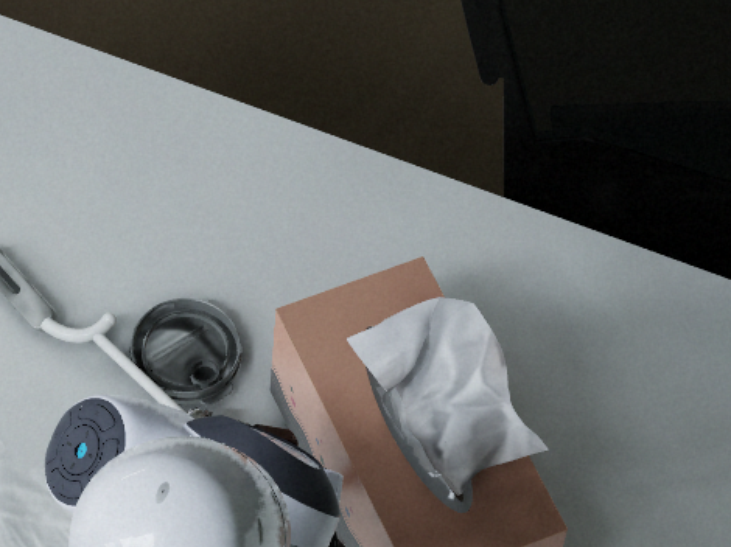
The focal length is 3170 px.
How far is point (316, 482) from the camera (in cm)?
193.7
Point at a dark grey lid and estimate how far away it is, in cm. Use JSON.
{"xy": [174, 356], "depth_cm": 236.4}
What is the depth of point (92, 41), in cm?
338.3
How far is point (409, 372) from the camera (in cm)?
220.4
